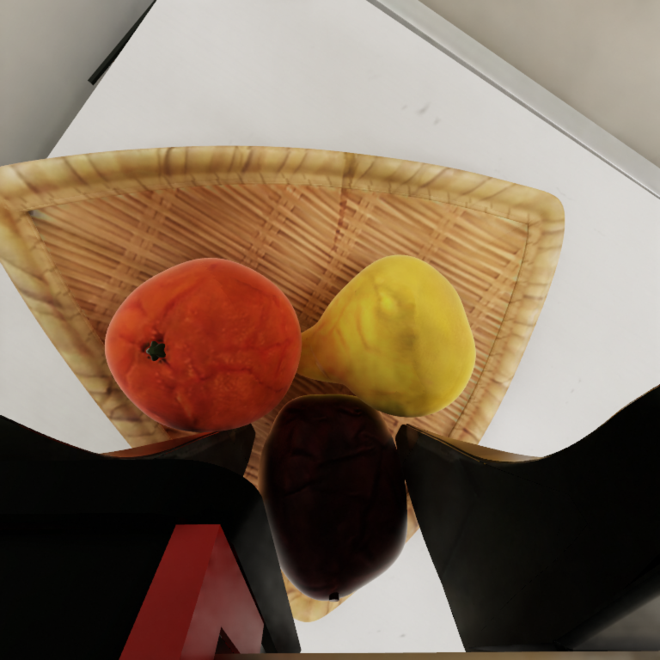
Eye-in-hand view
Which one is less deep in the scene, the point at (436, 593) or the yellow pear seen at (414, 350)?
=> I'd say the yellow pear seen at (414, 350).
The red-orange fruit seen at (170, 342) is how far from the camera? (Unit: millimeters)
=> That's 78 mm.
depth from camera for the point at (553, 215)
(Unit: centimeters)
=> Estimated at 12.0 cm.
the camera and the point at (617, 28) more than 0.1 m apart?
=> yes
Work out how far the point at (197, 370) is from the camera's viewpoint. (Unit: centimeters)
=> Roughly 7.9 cm.
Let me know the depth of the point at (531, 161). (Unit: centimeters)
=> Somewhere near 17.4 cm.
